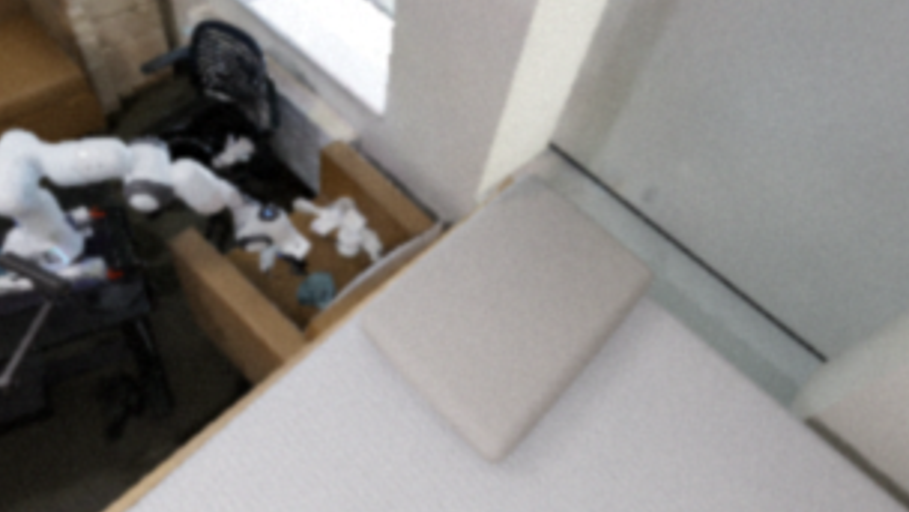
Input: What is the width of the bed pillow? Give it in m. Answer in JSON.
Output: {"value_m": 0.46}
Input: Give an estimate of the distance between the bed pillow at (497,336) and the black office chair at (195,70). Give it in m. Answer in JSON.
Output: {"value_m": 1.93}
